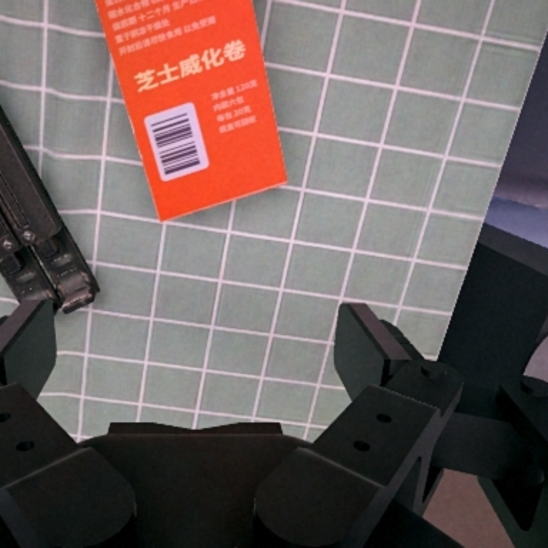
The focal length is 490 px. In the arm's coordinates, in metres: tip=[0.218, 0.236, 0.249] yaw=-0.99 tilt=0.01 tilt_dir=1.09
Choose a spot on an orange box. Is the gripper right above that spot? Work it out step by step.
Orange box: pixel (214, 114)
Where the gripper would land: (199, 202)
Gap right in the image ≈ 0.008 m
Gap up in the image ≈ 0.060 m
Image right, in the arm's axes = (cos(yaw), sin(yaw)) = (cos(-0.99), sin(-0.99)) = (0.549, -0.836)
Image up, in the arm's axes = (-sin(yaw), cos(yaw)) = (0.836, 0.549)
Move = gap right × image right + gap up × image up = 0.008 × (0.549, -0.836) + 0.060 × (0.836, 0.549) = (0.055, 0.026) m
Target = tip + move = (0.218, 0.236) + (0.055, 0.026) = (0.273, 0.262) m
Length of the move = √(0.055² + 0.026²) = 0.061 m
Lined up (within 0.02 m)? 0.061 ≥ 0.02, so no
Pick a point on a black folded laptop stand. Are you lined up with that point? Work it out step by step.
Black folded laptop stand: pixel (6, 206)
Where the gripper would land: (199, 202)
Gap right in the image ≈ -0.131 m
Gap up in the image ≈ -0.003 m
Image right, in the arm's axes = (cos(yaw), sin(yaw)) = (cos(-0.99), sin(-0.99)) = (0.549, -0.836)
Image up, in the arm's axes = (-sin(yaw), cos(yaw)) = (0.836, 0.549)
Move = gap right × image right + gap up × image up = -0.131 × (0.549, -0.836) + (-0.003) × (0.836, 0.549) = (-0.074, 0.108) m
Target = tip + move = (0.218, 0.236) + (-0.074, 0.108) = (0.144, 0.344) m
Length of the move = √((-0.074)² + 0.108²) = 0.131 m
Lined up (within 0.02 m)? 0.131 ≥ 0.02, so no
